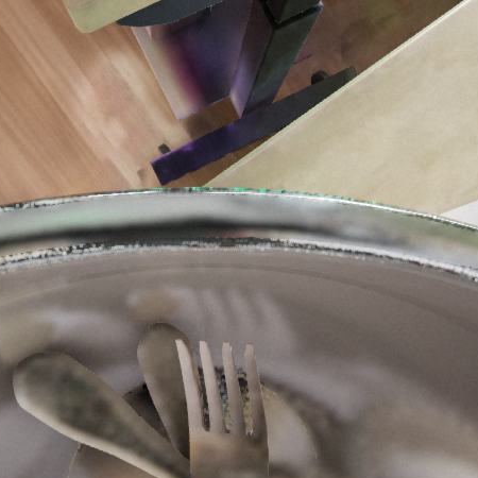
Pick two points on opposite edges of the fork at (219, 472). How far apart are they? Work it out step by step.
Actual size ≈ 2.6 cm
Edges: (191, 476), (268, 468)
Size in pixels = √((268 - 191)² + (476 - 468)²) = 77 px
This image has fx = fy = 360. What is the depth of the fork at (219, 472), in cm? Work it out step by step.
Distance = focal length × actual size / size in pixels = 360 × 2.6 / 77 = 12.2 cm
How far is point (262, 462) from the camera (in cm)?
11.4
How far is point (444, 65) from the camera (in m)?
0.18
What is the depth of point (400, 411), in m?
0.15
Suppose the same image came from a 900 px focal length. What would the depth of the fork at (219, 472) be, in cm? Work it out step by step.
Distance = focal length × actual size / size in pixels = 900 × 2.6 / 77 = 30.4 cm
